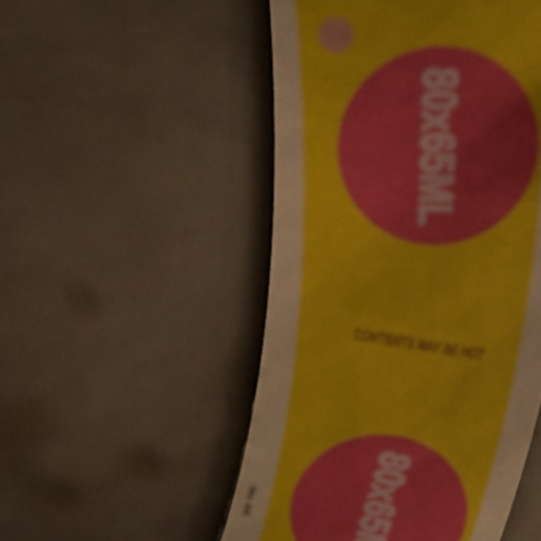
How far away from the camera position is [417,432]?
0.716ft

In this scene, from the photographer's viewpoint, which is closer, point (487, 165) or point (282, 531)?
point (487, 165)

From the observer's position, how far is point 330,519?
22.5 cm

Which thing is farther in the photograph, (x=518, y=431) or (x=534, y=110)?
(x=518, y=431)

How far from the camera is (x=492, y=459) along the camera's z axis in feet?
0.721

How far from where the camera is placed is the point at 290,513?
0.738 ft

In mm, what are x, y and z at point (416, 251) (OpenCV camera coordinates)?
(28, -4, 206)

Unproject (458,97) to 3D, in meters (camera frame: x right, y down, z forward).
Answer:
(0.034, -0.031, 0.197)

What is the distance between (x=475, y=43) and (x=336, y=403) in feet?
0.244

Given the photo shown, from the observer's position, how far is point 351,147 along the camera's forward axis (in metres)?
0.200

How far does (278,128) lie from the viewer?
0.200 m

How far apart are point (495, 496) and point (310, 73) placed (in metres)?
0.094

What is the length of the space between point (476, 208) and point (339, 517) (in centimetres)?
7.1

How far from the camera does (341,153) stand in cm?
20.1

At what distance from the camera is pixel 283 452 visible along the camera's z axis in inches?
8.69

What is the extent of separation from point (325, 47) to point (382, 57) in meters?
0.010

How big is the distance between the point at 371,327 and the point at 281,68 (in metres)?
0.052

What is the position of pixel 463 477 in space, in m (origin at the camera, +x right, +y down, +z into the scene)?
(0.040, 0.042, 0.221)

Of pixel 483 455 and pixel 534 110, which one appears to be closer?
pixel 534 110

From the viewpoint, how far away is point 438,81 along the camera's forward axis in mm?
196

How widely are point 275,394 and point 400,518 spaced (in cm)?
3.8
